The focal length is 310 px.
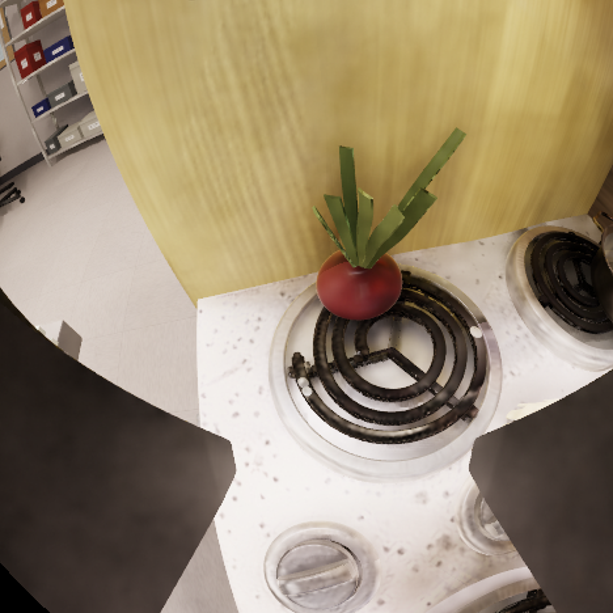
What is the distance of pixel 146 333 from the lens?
940mm

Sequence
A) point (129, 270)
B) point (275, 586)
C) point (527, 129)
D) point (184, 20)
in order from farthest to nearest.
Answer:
point (129, 270), point (527, 129), point (275, 586), point (184, 20)

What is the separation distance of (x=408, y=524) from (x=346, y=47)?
0.717 feet

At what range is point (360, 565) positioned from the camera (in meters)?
0.107

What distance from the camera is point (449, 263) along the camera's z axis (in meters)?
0.204

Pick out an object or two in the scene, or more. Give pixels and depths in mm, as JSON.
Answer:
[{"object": "stove knob", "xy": [333, 578], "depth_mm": 95}, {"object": "onion", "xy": [343, 280], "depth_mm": 159}]

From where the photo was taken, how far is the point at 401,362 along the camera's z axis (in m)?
0.156

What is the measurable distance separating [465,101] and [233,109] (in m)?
0.118

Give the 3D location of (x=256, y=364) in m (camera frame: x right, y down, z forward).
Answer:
(-0.030, 0.034, 0.179)

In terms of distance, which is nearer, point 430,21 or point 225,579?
point 430,21

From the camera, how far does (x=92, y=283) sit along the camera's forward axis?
110.6 cm

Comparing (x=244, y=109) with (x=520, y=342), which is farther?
(x=520, y=342)

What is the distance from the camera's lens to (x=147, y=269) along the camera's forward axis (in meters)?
1.108

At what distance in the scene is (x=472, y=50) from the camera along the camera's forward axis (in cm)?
9.7

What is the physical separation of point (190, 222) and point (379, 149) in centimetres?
10.9

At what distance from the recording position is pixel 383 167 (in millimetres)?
153

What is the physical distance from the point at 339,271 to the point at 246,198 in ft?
0.205

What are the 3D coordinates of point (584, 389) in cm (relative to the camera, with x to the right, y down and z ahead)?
(4.0, 1.4, 3.2)
